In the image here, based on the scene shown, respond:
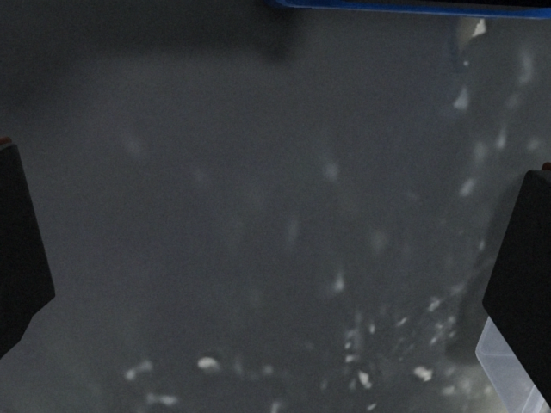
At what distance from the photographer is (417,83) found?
190 mm

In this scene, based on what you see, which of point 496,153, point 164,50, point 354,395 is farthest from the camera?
point 354,395

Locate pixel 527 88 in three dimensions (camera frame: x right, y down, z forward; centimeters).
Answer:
(12.2, -5.7, 20.4)

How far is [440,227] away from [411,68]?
0.082 metres

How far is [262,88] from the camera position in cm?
17.4

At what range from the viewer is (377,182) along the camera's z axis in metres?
0.201

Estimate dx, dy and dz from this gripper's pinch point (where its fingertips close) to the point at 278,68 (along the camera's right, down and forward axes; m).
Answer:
(0.001, -0.061, 0.107)

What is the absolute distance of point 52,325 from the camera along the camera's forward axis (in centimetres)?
18.5

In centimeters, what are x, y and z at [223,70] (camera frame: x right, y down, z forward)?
(-2.1, -5.5, 16.8)

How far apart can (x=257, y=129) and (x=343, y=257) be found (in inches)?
3.05

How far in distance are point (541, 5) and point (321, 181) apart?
10.2 centimetres

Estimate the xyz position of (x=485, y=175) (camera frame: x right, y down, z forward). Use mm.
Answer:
(107, -16, 214)

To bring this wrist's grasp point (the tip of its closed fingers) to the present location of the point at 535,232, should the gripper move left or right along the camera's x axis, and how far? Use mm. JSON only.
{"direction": "right", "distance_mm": 36}

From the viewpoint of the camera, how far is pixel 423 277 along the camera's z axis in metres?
0.225

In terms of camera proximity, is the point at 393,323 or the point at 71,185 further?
the point at 393,323

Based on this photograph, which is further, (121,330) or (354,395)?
(354,395)

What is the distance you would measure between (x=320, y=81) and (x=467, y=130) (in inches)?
3.12

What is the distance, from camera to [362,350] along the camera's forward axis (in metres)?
0.232

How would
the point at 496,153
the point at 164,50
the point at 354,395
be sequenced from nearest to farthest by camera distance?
the point at 164,50
the point at 496,153
the point at 354,395

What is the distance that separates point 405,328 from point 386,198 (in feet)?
0.260

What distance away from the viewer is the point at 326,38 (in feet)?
0.571

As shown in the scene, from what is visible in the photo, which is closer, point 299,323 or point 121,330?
point 121,330

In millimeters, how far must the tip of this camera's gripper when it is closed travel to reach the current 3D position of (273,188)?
123

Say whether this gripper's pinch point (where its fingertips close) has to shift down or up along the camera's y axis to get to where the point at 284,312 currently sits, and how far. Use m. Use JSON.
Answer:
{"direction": "down", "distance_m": 0.049}

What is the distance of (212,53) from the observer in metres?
0.165

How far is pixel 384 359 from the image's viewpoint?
0.237 m

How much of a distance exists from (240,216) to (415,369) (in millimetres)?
144
